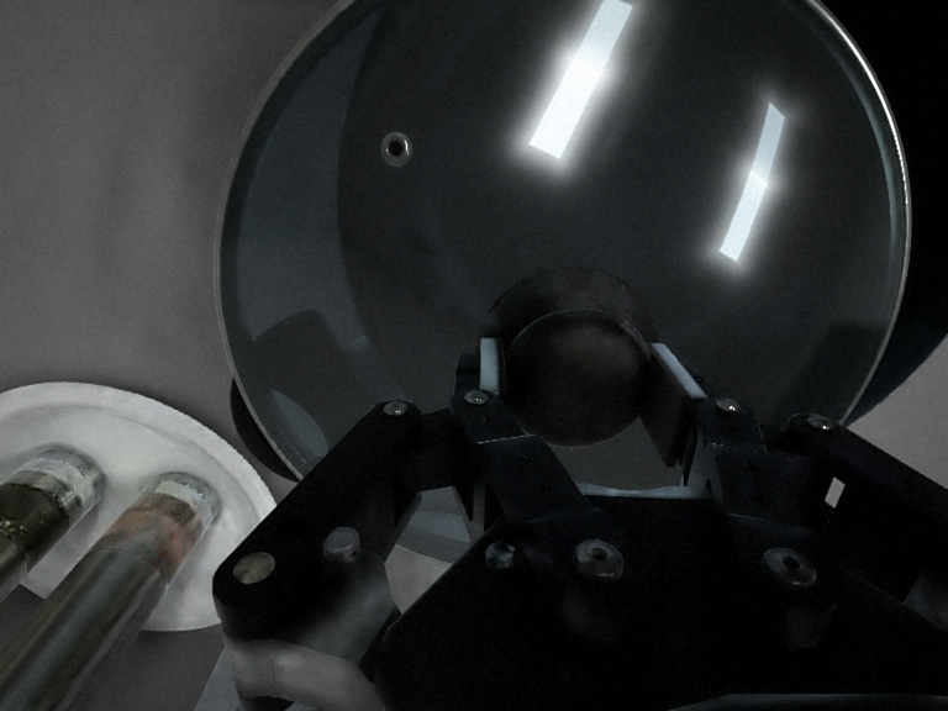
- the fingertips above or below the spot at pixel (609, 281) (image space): Below
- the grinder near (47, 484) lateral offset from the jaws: Left 30.8 cm
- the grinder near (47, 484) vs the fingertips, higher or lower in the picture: Lower
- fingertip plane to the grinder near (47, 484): 11.1 cm
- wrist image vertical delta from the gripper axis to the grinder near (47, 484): Down 14.5 cm
